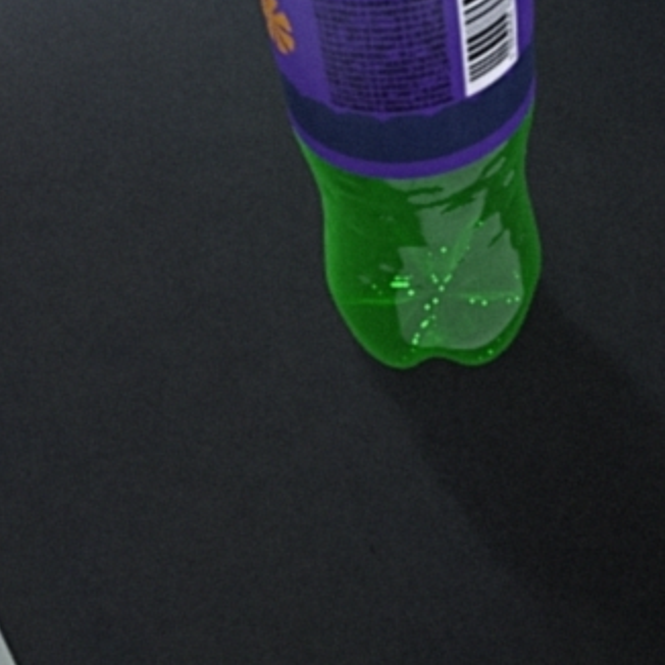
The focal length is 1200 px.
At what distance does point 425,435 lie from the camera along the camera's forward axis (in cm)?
34.9

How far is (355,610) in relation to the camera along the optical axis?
0.323 metres

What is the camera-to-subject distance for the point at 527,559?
324 mm

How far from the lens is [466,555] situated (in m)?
0.327

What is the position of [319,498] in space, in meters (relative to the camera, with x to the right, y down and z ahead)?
(-0.004, 0.046, 0.342)

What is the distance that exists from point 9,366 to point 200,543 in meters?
0.093

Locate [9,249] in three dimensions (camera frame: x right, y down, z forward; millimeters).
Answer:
(-111, -28, 412)

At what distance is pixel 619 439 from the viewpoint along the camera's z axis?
0.339m

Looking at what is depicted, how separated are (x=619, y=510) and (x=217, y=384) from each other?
124 mm

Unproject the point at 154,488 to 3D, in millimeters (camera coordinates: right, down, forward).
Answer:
(-51, 45, 352)

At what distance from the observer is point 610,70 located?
41.9 cm

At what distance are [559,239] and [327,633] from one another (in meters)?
0.143

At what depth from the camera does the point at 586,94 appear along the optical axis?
0.414 m

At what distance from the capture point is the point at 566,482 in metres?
0.334

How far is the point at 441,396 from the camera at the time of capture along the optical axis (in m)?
0.355
